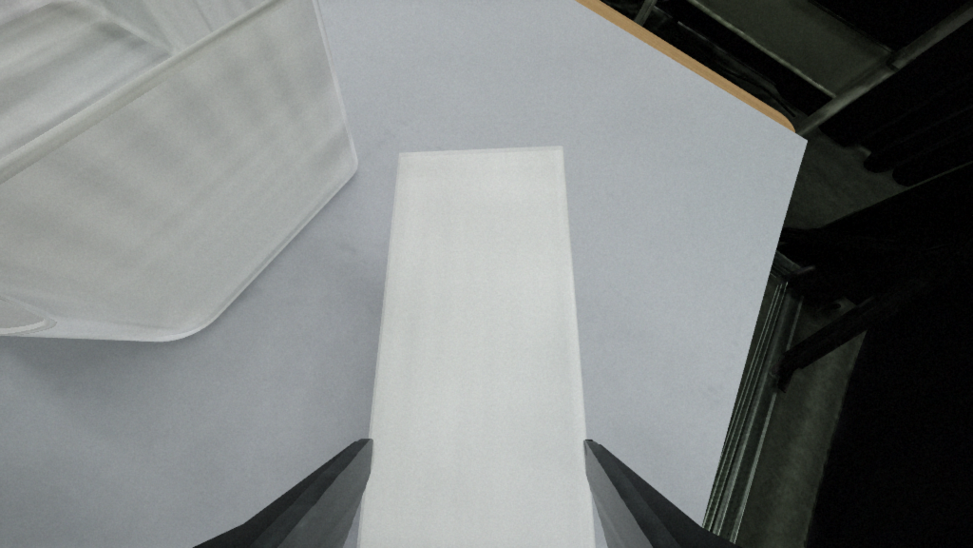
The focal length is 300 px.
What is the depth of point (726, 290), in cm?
19.1
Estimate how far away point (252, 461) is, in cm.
12.3
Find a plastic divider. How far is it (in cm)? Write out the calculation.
Position in the image: (442, 422)
Edge pixels: (378, 346), (579, 346)
Size in pixels = 579 - 378 = 201 px
Real size ≈ 5.3 cm
Depth = focal length · real size / size in pixels = 300 · 5.3 / 201 = 7.9 cm
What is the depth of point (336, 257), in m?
0.16
